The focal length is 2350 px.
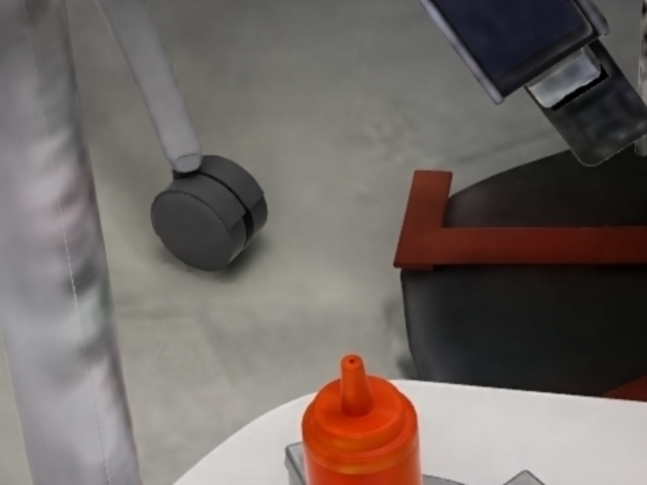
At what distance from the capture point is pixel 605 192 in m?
1.55

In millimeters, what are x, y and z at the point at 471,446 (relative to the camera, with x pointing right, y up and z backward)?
(53, -73, -838)

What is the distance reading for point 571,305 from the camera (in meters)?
1.46

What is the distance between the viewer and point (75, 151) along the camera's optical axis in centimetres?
47.2

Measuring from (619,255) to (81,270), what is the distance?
3.345 ft

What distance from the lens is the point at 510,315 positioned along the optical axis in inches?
57.52

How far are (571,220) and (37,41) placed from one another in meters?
1.10

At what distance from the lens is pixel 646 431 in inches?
33.00

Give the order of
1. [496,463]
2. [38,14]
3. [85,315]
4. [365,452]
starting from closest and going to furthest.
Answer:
[38,14] → [85,315] → [365,452] → [496,463]

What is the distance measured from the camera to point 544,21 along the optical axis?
552 mm

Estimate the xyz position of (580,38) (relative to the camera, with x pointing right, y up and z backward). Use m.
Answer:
(0.061, 0.048, -0.555)

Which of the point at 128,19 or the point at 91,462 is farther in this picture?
the point at 128,19

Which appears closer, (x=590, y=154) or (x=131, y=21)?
(x=590, y=154)

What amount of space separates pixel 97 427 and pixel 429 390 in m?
0.36

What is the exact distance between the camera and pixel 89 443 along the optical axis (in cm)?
51.5

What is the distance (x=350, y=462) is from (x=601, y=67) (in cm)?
16.0

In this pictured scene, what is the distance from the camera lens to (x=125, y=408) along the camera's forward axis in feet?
1.71
